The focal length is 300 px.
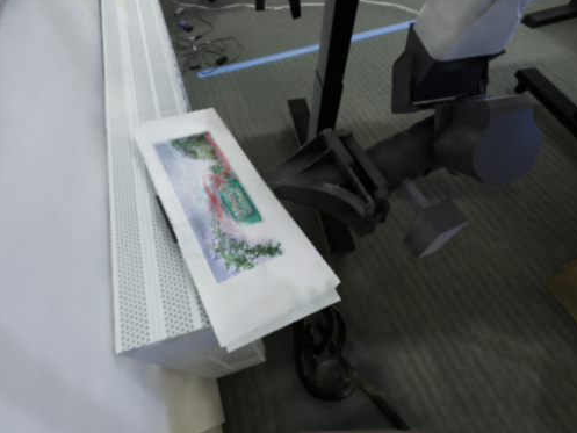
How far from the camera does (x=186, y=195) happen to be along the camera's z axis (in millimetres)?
322

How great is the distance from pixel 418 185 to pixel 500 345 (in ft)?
1.631

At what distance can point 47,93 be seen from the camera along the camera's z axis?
26.2cm

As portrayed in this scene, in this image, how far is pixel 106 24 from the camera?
53.8 cm

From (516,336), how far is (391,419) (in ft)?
1.275

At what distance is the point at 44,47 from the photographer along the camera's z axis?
284 mm

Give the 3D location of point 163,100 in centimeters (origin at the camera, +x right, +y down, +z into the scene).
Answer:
(-18.9, -17.4, 42.1)

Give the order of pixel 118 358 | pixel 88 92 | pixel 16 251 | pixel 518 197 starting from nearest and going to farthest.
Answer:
pixel 16 251 → pixel 118 358 → pixel 88 92 → pixel 518 197

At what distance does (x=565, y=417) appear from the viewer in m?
0.724

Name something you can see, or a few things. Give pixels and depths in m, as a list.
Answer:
- white picture card [266,278]: 0.290 m

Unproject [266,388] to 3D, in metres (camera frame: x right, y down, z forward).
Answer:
(-0.058, 0.410, 0.713)

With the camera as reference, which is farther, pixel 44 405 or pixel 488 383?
pixel 488 383

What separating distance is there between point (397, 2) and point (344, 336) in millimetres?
1818

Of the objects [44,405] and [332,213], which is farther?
[332,213]

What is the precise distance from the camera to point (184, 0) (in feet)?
5.679

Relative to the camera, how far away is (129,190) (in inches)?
13.15

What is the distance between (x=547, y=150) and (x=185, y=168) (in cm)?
130.6

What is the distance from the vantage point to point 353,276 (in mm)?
866
